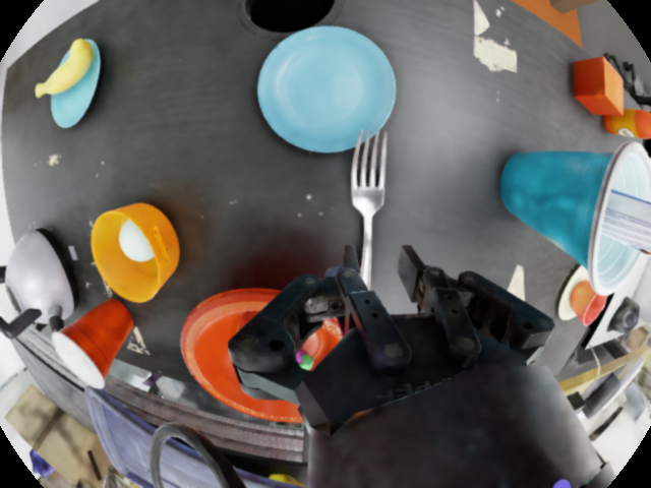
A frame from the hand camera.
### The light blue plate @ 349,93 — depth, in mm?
165 mm

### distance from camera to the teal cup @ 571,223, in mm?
104 mm

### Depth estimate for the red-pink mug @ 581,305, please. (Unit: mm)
204 mm

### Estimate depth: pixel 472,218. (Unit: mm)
202 mm

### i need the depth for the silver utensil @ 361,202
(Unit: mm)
196 mm

